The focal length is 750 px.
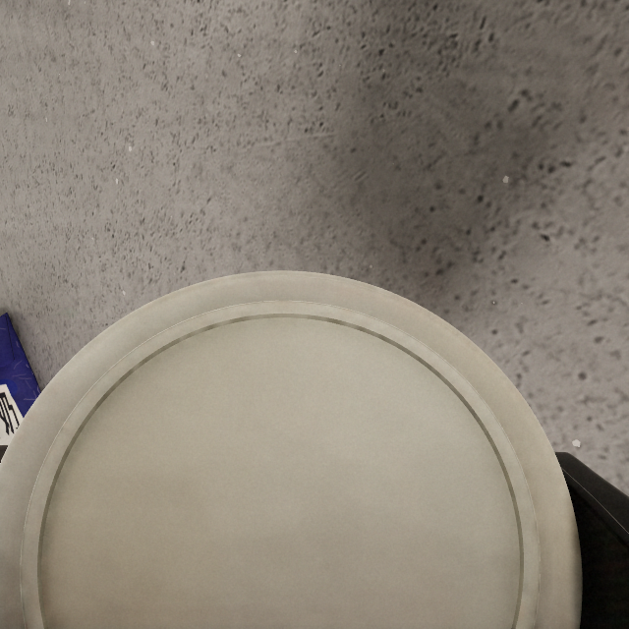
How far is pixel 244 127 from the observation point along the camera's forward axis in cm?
34.3

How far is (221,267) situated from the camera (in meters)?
0.373

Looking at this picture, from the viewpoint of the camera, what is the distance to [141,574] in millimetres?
89

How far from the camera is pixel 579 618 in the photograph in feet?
0.298

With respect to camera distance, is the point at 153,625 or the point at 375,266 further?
the point at 375,266

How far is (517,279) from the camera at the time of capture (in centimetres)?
26.3

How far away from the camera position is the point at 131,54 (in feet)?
1.283

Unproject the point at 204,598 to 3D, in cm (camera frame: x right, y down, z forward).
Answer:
(-1.3, 3.3, 8.8)

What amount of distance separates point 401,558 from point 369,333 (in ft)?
0.097

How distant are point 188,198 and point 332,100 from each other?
10.8 centimetres

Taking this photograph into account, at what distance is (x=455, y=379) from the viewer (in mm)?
99

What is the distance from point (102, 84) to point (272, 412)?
363 millimetres

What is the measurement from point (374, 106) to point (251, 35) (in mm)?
77

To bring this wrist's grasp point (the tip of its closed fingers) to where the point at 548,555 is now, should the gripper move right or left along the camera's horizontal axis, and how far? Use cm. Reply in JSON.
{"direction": "right", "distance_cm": 3.3}

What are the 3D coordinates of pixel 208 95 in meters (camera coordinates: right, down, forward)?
(-0.050, -0.104, 0.356)

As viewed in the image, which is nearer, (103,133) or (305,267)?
(305,267)

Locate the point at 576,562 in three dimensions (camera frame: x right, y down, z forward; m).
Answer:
(0.032, 0.031, 0.093)

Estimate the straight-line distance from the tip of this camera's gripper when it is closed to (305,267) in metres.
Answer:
0.222

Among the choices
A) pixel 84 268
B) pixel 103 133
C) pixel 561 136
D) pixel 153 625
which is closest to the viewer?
pixel 153 625

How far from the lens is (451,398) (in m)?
0.100

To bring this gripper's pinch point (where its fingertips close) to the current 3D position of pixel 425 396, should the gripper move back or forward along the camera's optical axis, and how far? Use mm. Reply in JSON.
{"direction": "back", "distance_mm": 18}

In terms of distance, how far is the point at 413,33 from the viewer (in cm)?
27.4

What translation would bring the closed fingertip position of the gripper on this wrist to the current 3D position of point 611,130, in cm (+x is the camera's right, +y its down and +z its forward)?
(9.7, -8.6, 11.5)

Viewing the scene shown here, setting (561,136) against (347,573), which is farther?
(561,136)

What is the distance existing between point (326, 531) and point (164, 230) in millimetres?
326

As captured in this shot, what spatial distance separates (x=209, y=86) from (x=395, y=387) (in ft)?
0.941

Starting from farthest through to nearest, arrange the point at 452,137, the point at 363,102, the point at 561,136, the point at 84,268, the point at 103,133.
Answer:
the point at 84,268
the point at 103,133
the point at 363,102
the point at 452,137
the point at 561,136
